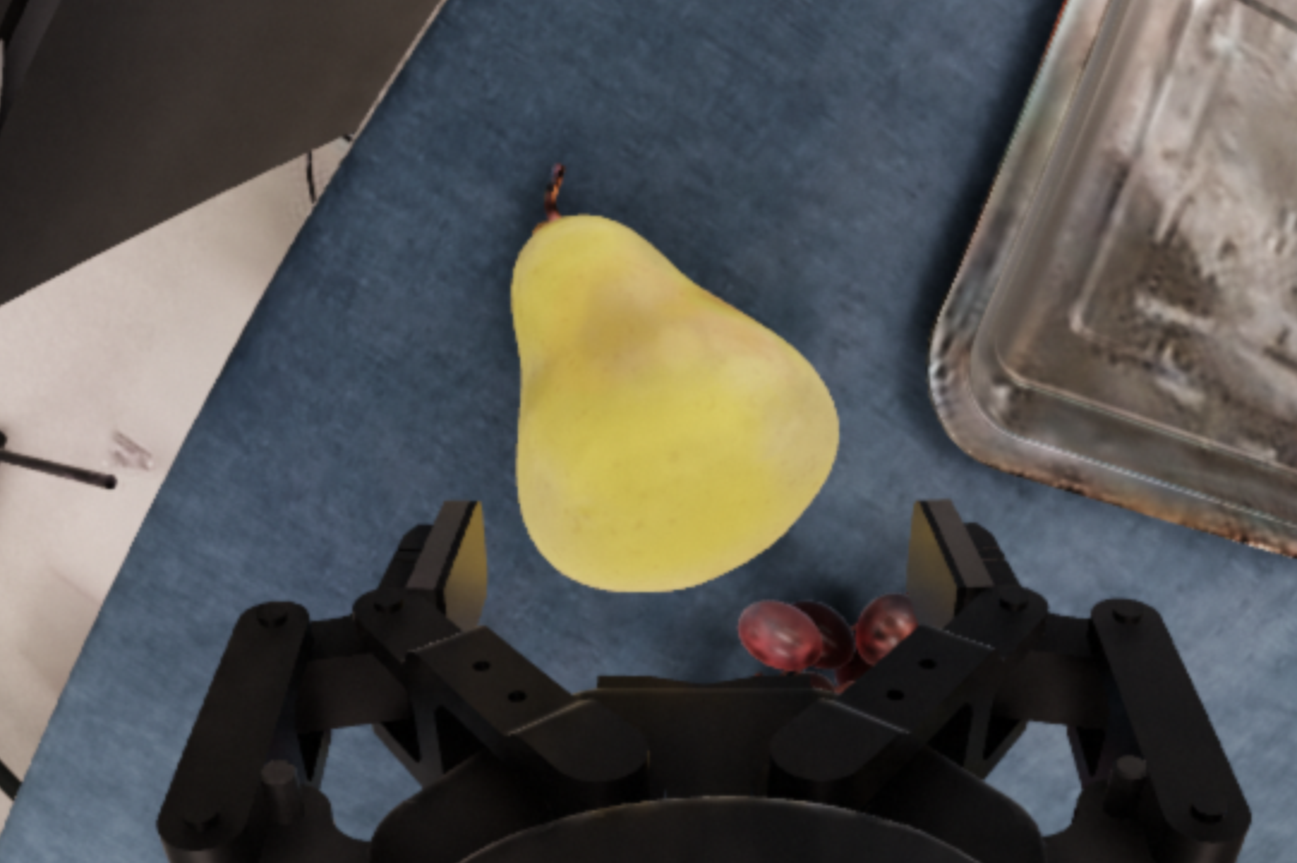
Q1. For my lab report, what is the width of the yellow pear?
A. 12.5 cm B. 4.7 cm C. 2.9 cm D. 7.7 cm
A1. D.

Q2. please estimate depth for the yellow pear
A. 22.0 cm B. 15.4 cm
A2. A.

